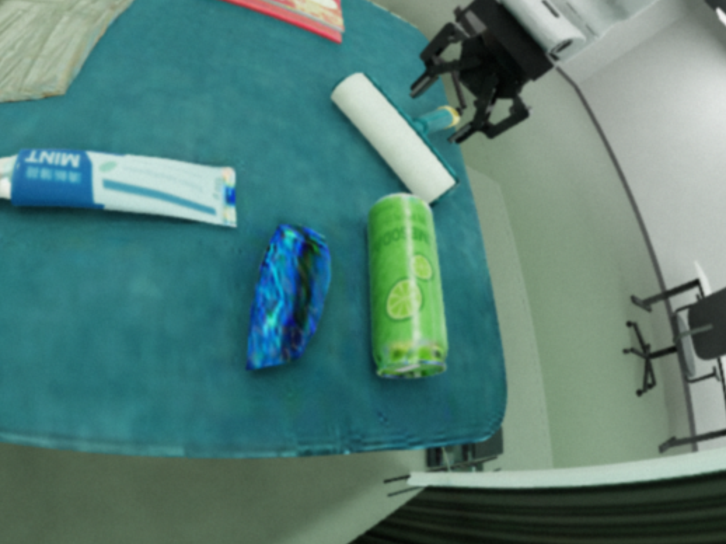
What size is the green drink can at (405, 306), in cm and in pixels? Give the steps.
Actual size ≈ 15.3 cm
Opposite edges: (394, 193), (413, 378)
Size in pixels = √((413 - 394)² + (378 - 193)²) = 186 px
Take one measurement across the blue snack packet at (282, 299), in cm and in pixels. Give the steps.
Actual size ≈ 5.0 cm
Opposite edges: (253, 292), (322, 309)
Size in pixels = √((322 - 253)² + (309 - 292)²) = 71 px
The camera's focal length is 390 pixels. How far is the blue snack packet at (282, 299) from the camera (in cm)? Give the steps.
Depth = focal length × actual size / size in pixels = 390 × 5.0 / 71 = 27.5 cm
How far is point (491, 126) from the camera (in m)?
0.39
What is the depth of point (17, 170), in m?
0.16
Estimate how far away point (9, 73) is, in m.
0.18
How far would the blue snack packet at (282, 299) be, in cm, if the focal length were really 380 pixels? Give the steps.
Depth = focal length × actual size / size in pixels = 380 × 5.0 / 71 = 26.8 cm
